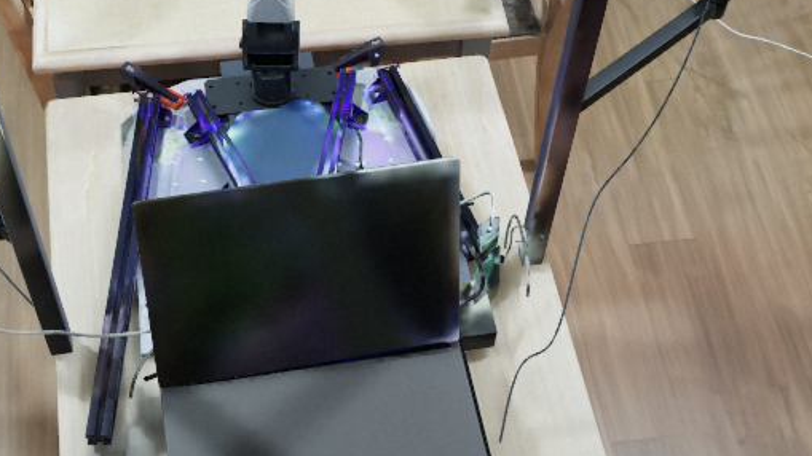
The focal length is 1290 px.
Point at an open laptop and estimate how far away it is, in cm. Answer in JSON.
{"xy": [329, 431], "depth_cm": 152.2}
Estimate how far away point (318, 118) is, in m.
1.910
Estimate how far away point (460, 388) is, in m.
1.558
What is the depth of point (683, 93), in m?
3.038
